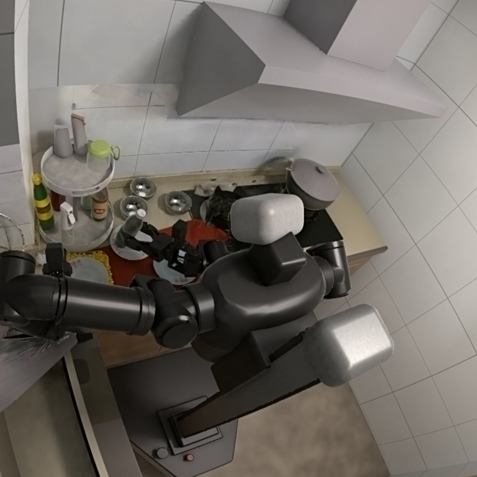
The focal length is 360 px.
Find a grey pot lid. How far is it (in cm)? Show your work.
Pixel: (327, 184)
Edges: (295, 159), (335, 199)
Span in pixels = sqrt((335 - 295)^2 + (199 - 159)^2) = 57 px
True span: about 26.7 cm
Distance from the camera = focal length * true span / span in pixels = 360 * 26.7 / 57 = 168.6 cm
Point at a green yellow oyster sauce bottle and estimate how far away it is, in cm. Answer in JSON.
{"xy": [47, 216], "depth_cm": 116.0}
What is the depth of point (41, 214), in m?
1.137
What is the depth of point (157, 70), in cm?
107.1
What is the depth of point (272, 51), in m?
0.790
